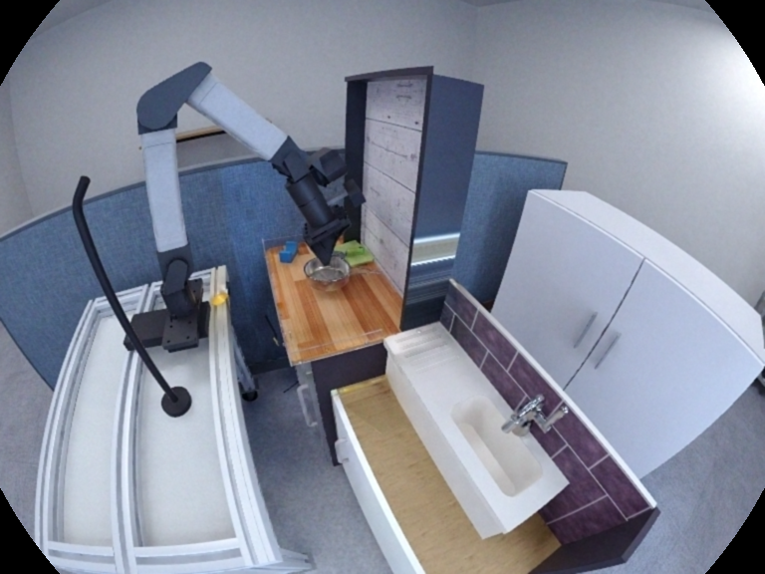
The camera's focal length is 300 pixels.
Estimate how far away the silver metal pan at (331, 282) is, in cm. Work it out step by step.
Actual size ~ 16.0 cm
Edge pixels: (306, 275), (381, 270)
Apparent size = sqrt((381 - 306)**2 + (275 - 270)**2) = 75 px
Depth = focal length * actual size / apparent size = 300 * 16.0 / 75 = 64.0 cm
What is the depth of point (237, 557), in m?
0.21
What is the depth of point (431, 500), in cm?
39.0
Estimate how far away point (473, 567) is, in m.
0.29
